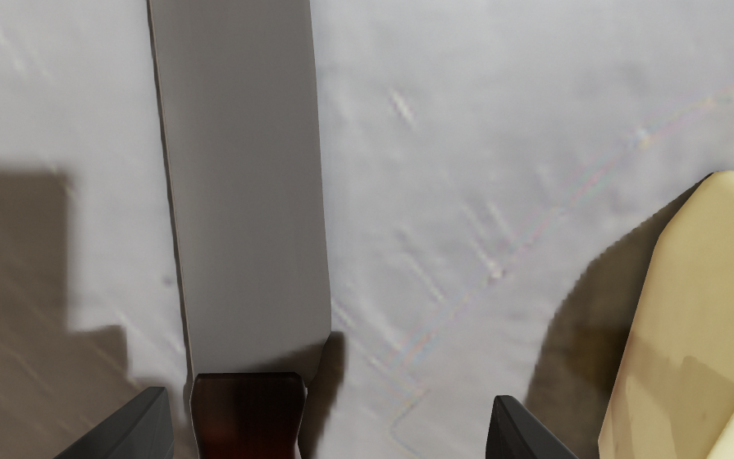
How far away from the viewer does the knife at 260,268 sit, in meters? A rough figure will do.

The camera is 0.16 meters from the knife at 260,268.

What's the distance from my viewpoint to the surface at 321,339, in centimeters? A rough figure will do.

I'd say 17 centimeters.

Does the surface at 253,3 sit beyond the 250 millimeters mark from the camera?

No

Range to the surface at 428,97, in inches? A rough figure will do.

It's 6 inches away.

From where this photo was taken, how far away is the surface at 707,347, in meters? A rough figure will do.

Roughly 0.14 meters.

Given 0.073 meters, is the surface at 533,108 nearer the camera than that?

No

